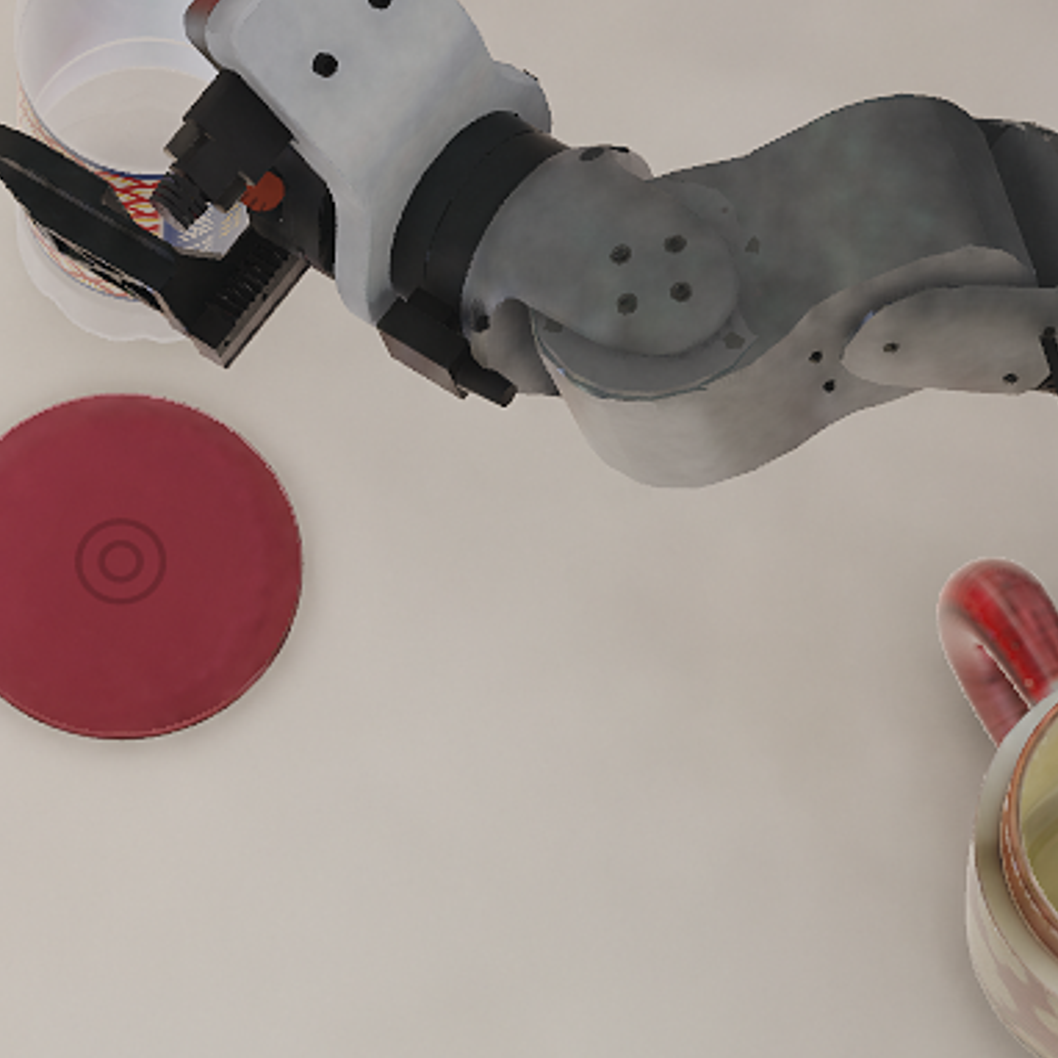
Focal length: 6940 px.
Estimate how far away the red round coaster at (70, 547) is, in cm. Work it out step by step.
Physical size ≈ 9.0 cm
Edge pixels: (121, 393), (121, 738)
Size in the image = 738 − 393 = 345 px
Distance from the camera = focal length × physical size ÷ size in the image = 6940 × 9.0 ÷ 345 = 181.0 cm
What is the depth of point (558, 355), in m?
1.520
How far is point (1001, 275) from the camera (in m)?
1.516
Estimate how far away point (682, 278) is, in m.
1.514
